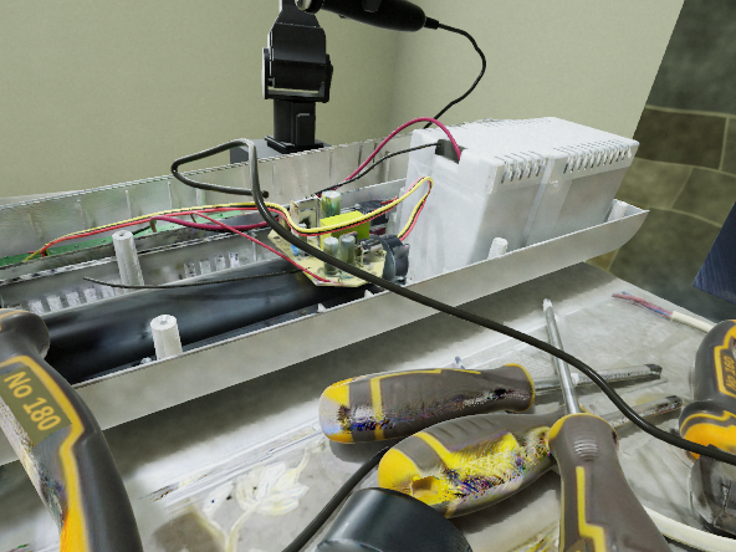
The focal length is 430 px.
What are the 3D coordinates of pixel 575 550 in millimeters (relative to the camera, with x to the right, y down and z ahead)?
(56, 74, 117)

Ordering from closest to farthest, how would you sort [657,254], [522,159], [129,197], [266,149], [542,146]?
[522,159], [542,146], [129,197], [266,149], [657,254]

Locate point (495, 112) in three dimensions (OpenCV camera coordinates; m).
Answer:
(0.612, -0.783, 2.064)

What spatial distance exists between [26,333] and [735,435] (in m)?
0.27

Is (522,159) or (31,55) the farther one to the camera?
(31,55)

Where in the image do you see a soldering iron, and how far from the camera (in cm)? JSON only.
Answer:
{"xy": [388, 15], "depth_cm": 31.8}

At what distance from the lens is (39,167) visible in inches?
68.68

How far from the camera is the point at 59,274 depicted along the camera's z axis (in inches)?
7.64

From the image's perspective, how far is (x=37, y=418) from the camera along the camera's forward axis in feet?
0.36

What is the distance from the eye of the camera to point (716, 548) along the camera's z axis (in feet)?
0.50

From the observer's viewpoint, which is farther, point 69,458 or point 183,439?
point 183,439

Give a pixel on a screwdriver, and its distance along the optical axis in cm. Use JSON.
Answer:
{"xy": [587, 451], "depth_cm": 14.4}

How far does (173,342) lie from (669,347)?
0.29 m

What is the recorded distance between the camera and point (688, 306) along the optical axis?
0.87m

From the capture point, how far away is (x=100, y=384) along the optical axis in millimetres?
147

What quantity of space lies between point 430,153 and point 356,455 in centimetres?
17.3

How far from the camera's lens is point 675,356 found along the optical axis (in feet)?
0.87

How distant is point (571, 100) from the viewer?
176.7cm

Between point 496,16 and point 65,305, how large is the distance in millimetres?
2231
